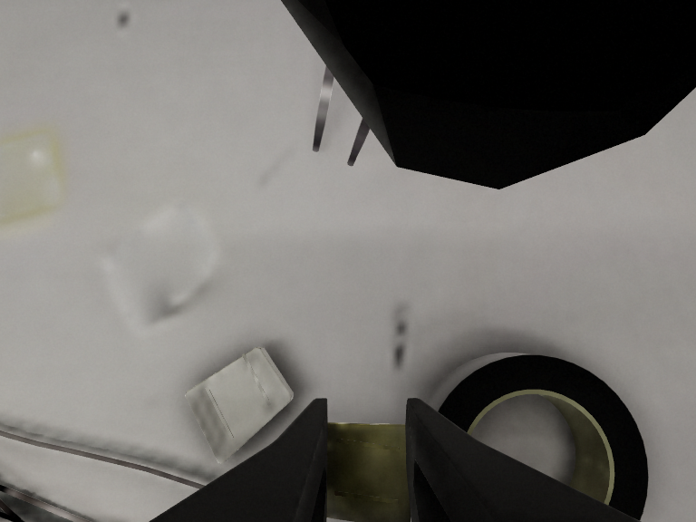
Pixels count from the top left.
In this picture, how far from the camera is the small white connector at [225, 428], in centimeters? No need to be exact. The depth is 16 centimeters.
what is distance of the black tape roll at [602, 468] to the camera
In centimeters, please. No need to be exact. That's 15 centimeters.
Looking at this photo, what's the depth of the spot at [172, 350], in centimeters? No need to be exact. Depth: 17 centimeters.
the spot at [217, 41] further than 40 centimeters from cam No
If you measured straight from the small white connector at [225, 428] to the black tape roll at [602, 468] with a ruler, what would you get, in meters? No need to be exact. Approximately 0.10 meters.
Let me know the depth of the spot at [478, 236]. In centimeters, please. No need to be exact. Approximately 17 centimeters.
